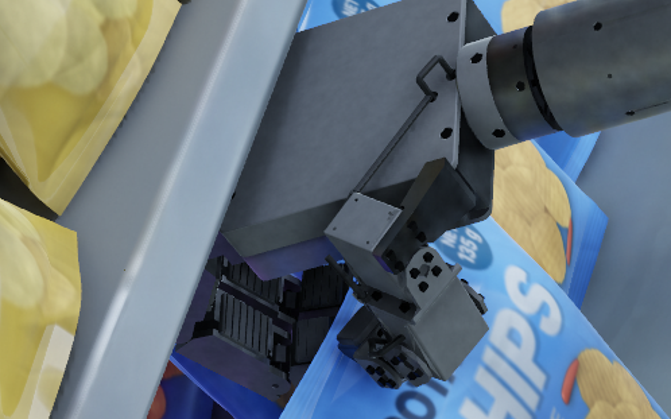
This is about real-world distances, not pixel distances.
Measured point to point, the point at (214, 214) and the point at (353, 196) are 0.2 feet apart.
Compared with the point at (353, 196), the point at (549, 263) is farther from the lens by 1.2 feet.
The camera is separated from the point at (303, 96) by 4.3 feet.
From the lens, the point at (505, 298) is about 4.6 feet away.
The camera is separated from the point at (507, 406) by 4.5 feet.
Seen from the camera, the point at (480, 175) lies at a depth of 4.1 feet.
